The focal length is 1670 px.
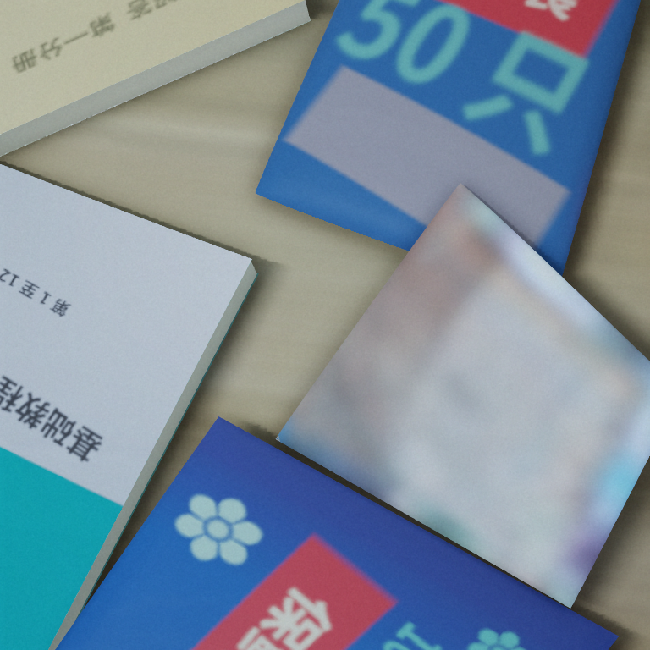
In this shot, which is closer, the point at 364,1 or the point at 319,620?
the point at 319,620

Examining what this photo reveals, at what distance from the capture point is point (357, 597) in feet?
2.585

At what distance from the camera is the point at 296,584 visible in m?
0.792

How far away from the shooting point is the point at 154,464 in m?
0.840

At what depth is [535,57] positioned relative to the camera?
33.59 inches

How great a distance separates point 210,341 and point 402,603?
0.163 metres

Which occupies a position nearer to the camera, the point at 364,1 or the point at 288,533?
the point at 288,533

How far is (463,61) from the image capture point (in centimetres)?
85.8

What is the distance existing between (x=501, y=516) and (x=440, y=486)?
33mm

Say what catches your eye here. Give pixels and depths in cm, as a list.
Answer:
- silvery white packet (441, 418): 81.0 cm

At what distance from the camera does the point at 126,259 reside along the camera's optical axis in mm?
852

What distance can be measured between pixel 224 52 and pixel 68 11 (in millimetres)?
86

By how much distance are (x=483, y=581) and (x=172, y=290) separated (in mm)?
212

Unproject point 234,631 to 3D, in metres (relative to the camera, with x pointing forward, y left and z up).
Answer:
(0.789, 0.042, -0.145)

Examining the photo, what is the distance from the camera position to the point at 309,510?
0.802 metres

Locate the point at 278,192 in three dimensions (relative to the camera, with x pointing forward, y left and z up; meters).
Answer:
(0.866, 0.024, 0.068)

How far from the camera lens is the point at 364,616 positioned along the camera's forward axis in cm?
78.5
